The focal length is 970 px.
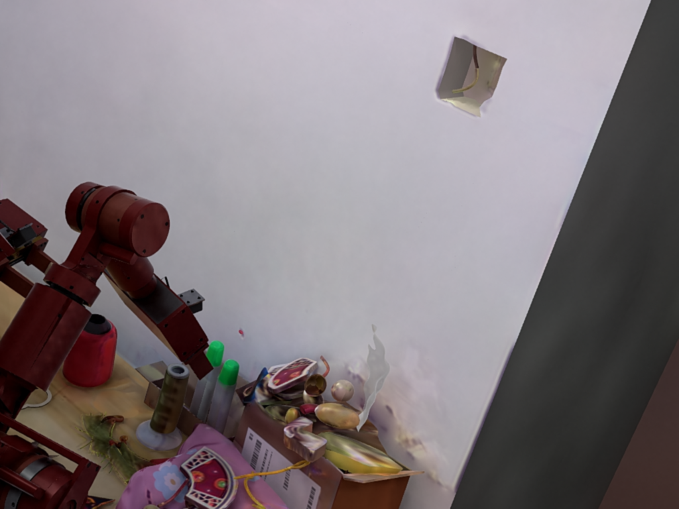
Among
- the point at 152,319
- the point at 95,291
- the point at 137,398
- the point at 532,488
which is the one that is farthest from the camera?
the point at 532,488

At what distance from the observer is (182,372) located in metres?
1.317

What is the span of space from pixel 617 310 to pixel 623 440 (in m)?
0.637

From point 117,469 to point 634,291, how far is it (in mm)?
808

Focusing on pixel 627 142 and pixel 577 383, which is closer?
pixel 627 142

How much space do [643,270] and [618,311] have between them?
0.238 feet

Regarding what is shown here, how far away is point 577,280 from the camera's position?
4.068 feet

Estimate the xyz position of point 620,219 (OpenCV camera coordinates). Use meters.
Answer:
(0.366, -0.045, 1.266)

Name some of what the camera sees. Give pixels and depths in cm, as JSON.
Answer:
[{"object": "green capped bottle", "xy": [222, 391], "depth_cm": 132.1}, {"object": "red fan pendant", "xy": [213, 480], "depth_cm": 118.2}, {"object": "olive thread spool", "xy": [164, 413], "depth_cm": 132.6}, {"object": "green tassel", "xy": [102, 439], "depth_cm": 131.1}]

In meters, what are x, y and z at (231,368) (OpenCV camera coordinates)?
(-0.145, 0.153, 1.306)

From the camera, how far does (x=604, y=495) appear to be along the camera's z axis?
2.129m

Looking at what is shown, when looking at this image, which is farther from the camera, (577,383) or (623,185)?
(577,383)

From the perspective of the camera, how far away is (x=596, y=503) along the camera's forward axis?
209.7 cm

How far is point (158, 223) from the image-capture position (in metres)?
1.025

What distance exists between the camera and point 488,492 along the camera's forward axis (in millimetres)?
1373

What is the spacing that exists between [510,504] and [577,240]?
527 mm

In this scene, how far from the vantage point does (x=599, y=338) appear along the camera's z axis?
1.464 m

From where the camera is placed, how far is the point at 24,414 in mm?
1321
